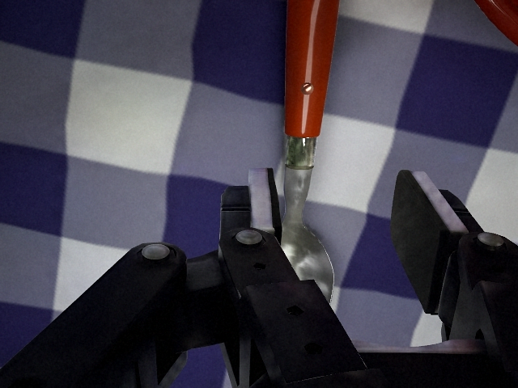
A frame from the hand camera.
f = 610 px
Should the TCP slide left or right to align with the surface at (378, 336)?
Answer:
right
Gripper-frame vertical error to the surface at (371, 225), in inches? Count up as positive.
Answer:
-2.3
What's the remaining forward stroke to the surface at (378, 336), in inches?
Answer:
3.5
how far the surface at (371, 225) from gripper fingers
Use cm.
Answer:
11.1
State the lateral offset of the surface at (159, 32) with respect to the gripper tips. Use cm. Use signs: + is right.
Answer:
-5.5
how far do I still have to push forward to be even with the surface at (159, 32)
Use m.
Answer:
0.090
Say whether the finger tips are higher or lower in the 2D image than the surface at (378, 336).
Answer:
higher
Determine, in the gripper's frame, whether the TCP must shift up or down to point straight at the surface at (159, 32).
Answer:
up
